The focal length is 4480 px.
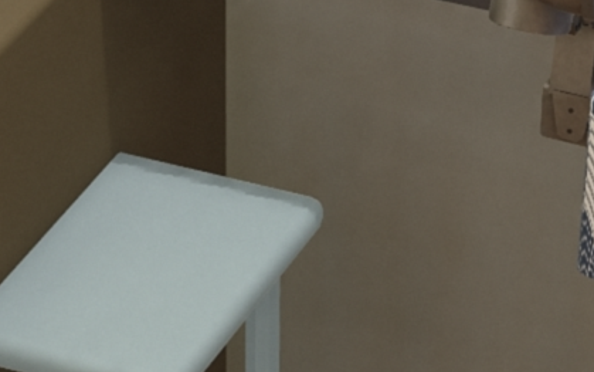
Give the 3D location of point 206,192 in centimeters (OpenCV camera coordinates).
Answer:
(-7.4, 0.5, 364.9)

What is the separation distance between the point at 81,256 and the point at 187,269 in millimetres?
87

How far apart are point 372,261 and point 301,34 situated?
0.232 meters

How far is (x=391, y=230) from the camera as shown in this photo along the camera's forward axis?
405.0cm

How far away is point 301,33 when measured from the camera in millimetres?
3987

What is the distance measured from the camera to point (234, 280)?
353.7 cm

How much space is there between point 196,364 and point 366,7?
0.590 m

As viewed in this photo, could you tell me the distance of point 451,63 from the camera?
393.2cm

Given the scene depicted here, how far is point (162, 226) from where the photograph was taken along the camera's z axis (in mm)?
3604

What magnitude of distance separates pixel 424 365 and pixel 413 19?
1.184ft

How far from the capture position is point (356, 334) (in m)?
4.126

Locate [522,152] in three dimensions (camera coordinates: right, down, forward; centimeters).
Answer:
(19.9, -2.9, 394.5)

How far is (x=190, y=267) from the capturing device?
11.655 feet

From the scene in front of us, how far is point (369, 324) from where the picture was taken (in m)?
4.114

